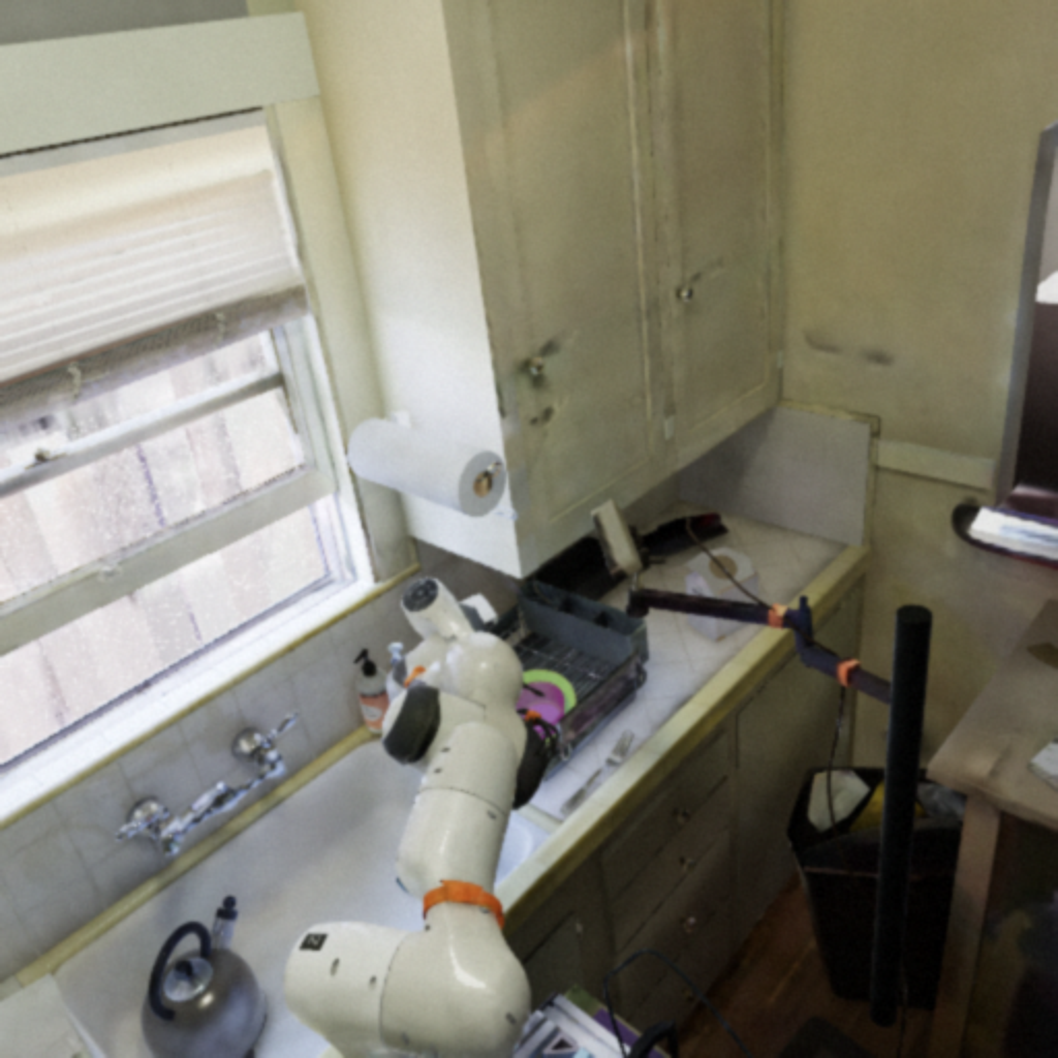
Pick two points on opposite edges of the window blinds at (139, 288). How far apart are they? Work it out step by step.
Actual size ≈ 33.0 cm
Edge pixels: (111, 138), (155, 373)
Apparent size = sqrt((155 - 111)^2 + (373 - 138)^2) = 239 px
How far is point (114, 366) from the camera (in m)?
1.378
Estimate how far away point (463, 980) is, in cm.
89.1
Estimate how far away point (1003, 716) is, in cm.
173.7
